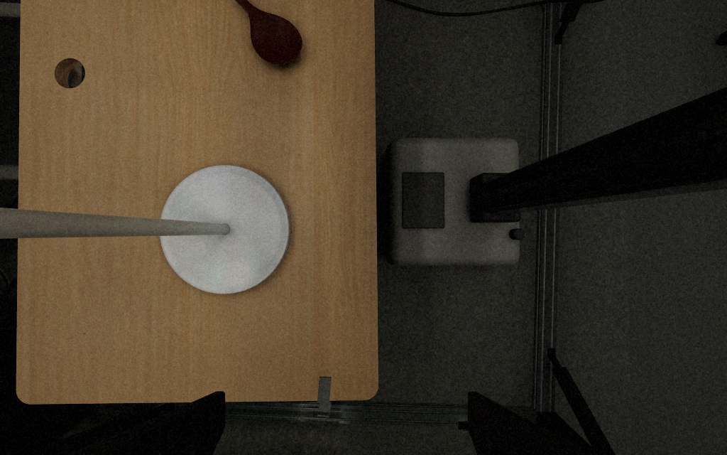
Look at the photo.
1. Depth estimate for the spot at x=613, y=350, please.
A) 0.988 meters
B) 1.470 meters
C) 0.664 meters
A) 0.988 meters
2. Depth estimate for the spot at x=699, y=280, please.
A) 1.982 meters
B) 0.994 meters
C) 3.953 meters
B) 0.994 meters
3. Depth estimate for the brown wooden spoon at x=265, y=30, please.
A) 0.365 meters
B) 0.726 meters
A) 0.365 meters
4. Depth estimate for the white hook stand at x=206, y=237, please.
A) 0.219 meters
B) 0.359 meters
B) 0.359 meters
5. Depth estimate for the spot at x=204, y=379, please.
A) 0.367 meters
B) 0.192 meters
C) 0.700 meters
A) 0.367 meters
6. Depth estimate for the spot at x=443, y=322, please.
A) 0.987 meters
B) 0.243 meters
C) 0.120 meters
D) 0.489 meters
A) 0.987 meters
